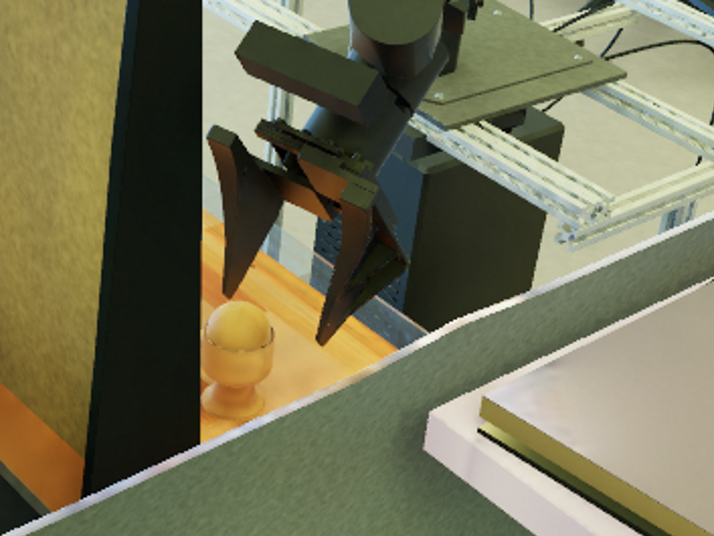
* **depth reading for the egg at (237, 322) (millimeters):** 933
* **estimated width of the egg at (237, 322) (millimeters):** 41
